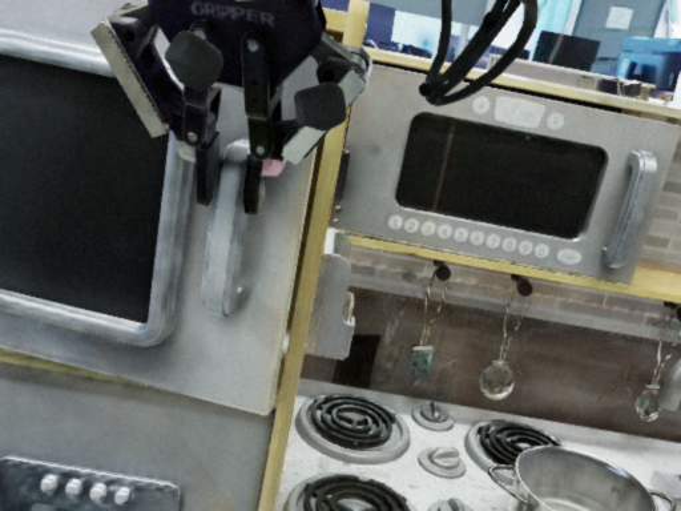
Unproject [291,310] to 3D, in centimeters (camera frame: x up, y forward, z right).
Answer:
(-5.0, 64.5, -4.4)

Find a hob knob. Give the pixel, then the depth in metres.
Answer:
(440, 415), 0.866 metres

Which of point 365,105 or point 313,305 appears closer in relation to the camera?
point 313,305

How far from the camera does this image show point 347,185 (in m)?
0.683

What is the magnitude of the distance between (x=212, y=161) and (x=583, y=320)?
2.030 ft

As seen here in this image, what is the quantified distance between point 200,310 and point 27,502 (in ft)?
0.730

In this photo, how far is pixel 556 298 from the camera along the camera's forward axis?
2.809 ft

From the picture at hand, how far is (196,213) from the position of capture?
0.431 meters

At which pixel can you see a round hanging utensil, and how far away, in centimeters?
(492, 378), 85.3 centimeters

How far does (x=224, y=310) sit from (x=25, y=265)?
0.144 m

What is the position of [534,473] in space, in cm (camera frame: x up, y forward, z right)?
(-21.8, 70.9, 19.4)

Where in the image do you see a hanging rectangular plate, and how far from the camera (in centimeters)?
[424,350], 84.3 centimeters

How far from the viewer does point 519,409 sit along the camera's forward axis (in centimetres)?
92.9

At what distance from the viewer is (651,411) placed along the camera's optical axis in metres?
0.864

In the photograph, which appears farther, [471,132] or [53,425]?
[471,132]

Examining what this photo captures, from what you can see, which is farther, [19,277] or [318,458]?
[318,458]

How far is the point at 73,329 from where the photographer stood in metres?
0.461

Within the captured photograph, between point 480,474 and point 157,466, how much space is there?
1.312ft

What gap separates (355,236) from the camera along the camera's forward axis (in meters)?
0.697

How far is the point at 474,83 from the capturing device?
29.9 cm
